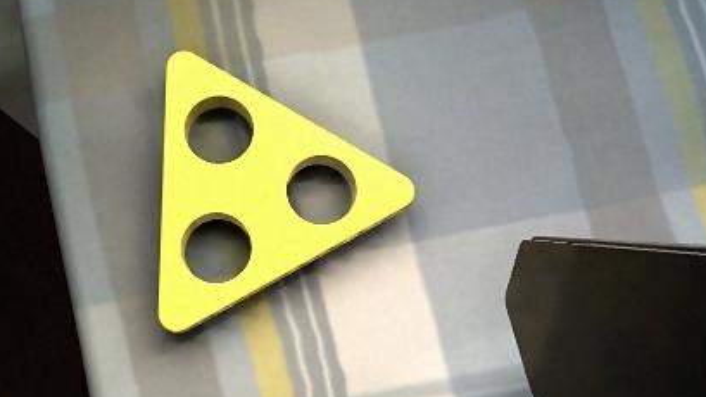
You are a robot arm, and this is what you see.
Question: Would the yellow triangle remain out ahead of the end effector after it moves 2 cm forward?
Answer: Yes.

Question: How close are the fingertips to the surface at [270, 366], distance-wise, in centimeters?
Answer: 5.1 cm.

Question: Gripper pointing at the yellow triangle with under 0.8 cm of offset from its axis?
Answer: No.

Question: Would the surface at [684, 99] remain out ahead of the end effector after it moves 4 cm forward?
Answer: Yes.

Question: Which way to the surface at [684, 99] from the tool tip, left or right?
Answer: Right.

